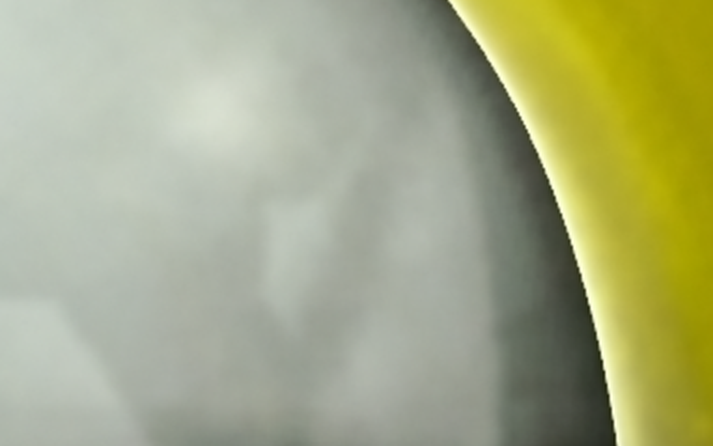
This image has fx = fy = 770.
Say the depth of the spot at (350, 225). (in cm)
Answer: ~7.9 centimetres
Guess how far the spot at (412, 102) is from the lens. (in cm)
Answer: ~7.6 centimetres
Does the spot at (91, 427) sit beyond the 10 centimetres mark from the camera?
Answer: no
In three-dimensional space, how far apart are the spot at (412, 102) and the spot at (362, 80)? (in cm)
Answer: ~0.5 centimetres
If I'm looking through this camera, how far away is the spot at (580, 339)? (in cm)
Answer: ~8.6 centimetres
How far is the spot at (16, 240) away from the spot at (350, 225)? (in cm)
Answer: ~3.4 centimetres
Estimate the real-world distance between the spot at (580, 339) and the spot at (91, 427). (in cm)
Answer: ~5.4 centimetres
